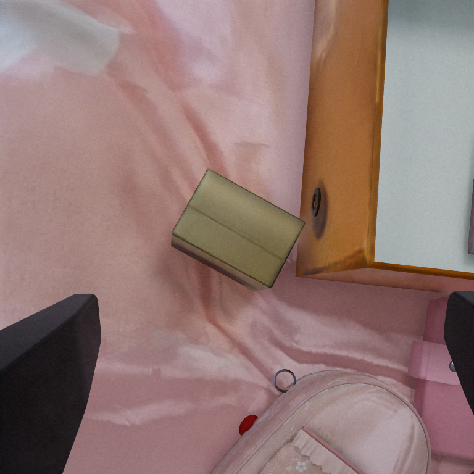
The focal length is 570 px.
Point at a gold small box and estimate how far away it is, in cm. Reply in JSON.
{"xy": [252, 227], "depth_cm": 29.1}
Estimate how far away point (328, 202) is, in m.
0.29
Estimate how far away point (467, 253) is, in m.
0.36
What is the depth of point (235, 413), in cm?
33.1
